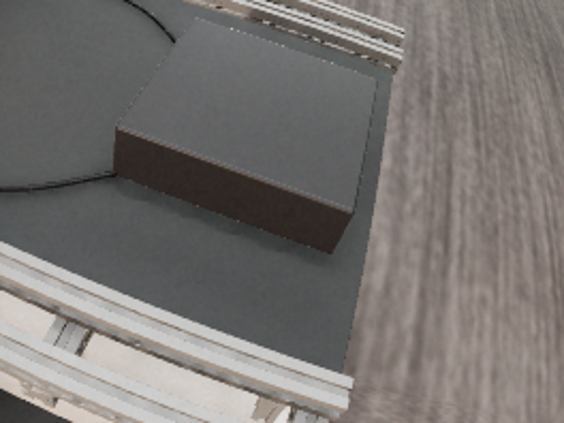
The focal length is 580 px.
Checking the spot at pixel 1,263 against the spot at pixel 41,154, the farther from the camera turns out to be the spot at pixel 41,154.
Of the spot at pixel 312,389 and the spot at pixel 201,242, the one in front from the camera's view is the spot at pixel 312,389.
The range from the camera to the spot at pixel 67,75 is 0.656 m.
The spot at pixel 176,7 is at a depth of 0.810 m.
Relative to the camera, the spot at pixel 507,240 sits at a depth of 1.844 m.
